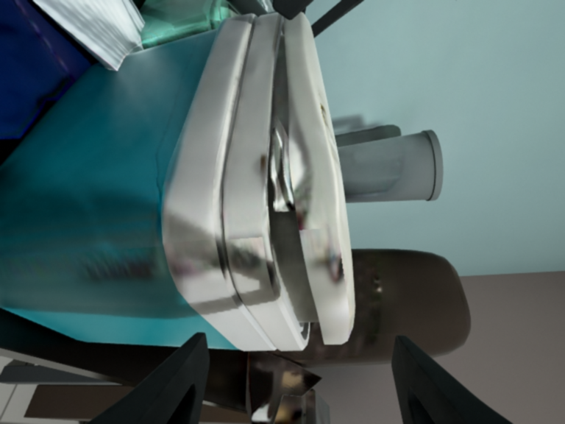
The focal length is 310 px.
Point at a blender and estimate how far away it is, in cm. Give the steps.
Location: (376, 174)
Endpoints: (387, 138), (397, 200)
Apparent size = sqrt((397 - 387)^2 + (200 - 138)^2) = 63 px
Actual size ≈ 13.1 cm
Distance = focal length * actual size / apparent size = 310 * 13.1 / 63 = 64.5 cm
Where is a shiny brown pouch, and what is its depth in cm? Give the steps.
Location: (296, 380)
Endpoints: (246, 386), (310, 389)
Apparent size = sqrt((310 - 246)^2 + (389 - 386)^2) = 64 px
Actual size ≈ 13.0 cm
Distance = focal length * actual size / apparent size = 310 * 13.0 / 64 = 63.0 cm
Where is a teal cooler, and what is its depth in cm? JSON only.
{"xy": [165, 254], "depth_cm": 13.6}
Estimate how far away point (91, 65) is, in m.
0.275
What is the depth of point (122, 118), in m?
0.190
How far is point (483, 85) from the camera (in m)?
0.637
